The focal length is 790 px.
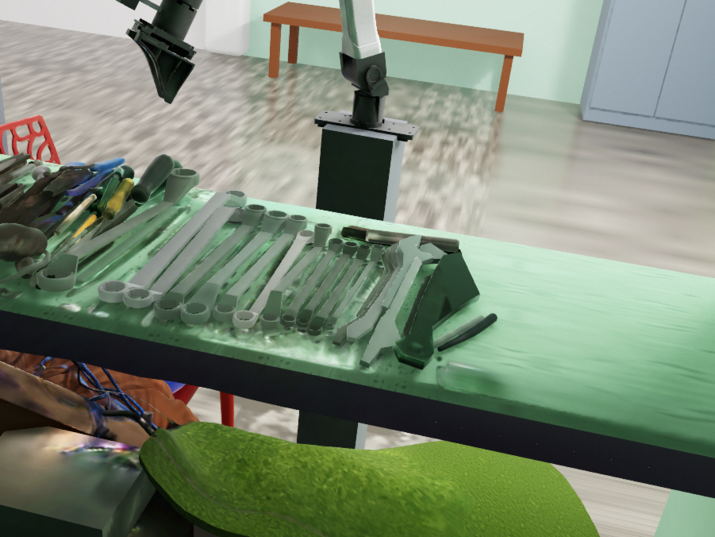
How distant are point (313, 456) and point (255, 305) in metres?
0.437

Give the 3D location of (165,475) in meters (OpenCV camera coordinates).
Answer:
(-0.271, 0.292, 1.120)

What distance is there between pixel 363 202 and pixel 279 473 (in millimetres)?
576

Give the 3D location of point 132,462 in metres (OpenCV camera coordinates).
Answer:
(-0.333, 0.287, 1.171)

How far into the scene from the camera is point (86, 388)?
1268mm

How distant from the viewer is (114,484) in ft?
3.706

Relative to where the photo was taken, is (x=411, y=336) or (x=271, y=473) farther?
(x=271, y=473)

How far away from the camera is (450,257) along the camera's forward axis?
3.323 ft

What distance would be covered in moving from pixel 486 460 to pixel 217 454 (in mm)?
444

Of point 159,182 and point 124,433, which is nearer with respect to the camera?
point 159,182

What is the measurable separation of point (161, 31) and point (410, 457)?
80.2 centimetres

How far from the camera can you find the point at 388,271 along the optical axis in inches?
39.50

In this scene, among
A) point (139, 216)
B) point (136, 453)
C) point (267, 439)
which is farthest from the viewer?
point (267, 439)

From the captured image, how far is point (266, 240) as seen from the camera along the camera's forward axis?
3.416 ft

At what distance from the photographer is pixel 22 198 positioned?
3.295 feet

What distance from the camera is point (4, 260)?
2.918 ft

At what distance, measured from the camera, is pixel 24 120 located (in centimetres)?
179.4
